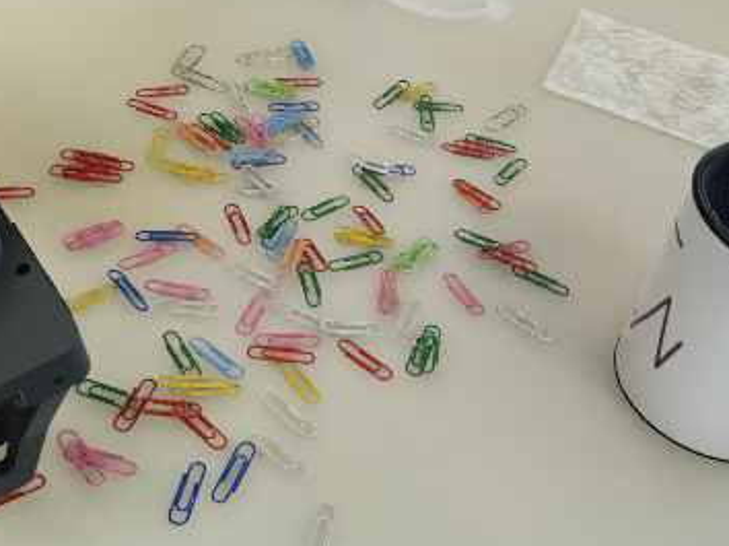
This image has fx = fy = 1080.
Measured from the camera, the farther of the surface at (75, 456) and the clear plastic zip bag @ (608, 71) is the clear plastic zip bag @ (608, 71).
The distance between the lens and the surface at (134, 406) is 0.395 m.
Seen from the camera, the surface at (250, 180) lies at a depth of 0.502 m.
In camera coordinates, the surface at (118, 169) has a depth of 0.497 m.
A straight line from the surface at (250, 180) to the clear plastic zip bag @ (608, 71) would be 0.237 m long.
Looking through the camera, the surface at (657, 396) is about 0.425 m away.
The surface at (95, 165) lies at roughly 0.496 m from the camera.
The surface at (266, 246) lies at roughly 0.473 m from the camera.
